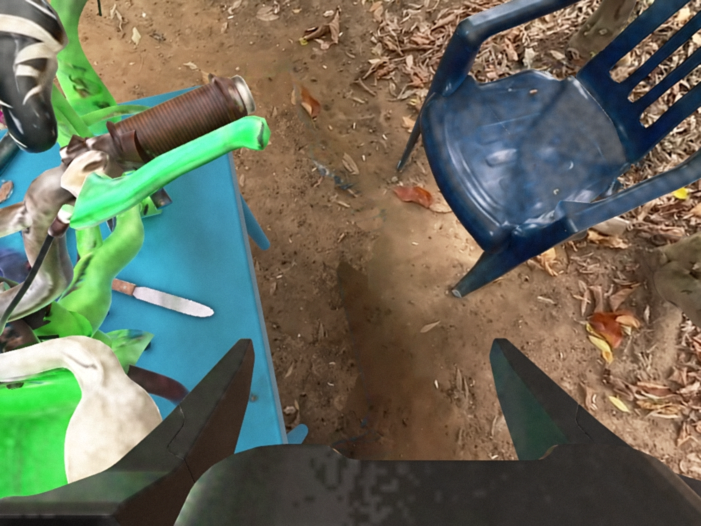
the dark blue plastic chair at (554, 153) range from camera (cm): 96.6
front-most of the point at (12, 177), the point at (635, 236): point at (12, 177)
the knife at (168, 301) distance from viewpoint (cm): 60.9
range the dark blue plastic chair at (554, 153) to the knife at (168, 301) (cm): 90.5
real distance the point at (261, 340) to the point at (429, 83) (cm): 122.4
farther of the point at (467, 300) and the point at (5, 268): point at (467, 300)
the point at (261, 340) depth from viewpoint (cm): 60.0
